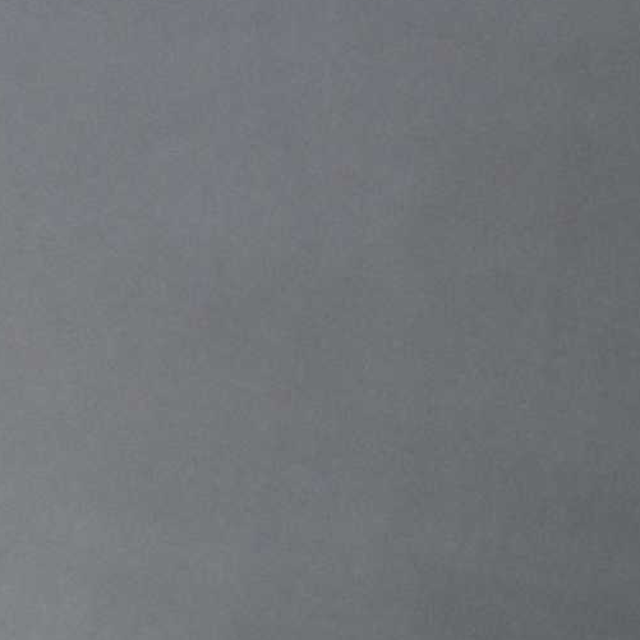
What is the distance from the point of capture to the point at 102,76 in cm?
6.1

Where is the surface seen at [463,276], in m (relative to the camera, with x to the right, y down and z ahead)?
(0.005, -0.002, 0.056)

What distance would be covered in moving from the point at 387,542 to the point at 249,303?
1.1 cm

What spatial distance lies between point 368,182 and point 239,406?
1.2 cm

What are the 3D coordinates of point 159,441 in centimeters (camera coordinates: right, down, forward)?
(-0.6, 0.4, 5.1)

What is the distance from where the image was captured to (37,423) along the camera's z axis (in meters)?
0.05

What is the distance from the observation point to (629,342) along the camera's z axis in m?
0.05

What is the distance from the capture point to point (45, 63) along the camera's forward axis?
0.06 metres

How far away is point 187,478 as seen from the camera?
0.166 feet

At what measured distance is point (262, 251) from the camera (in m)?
0.06

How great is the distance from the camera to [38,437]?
5.1cm

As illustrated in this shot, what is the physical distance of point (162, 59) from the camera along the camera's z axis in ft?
0.20

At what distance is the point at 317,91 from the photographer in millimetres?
61

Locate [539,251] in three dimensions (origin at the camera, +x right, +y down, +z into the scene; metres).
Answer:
(0.008, -0.003, 0.057)
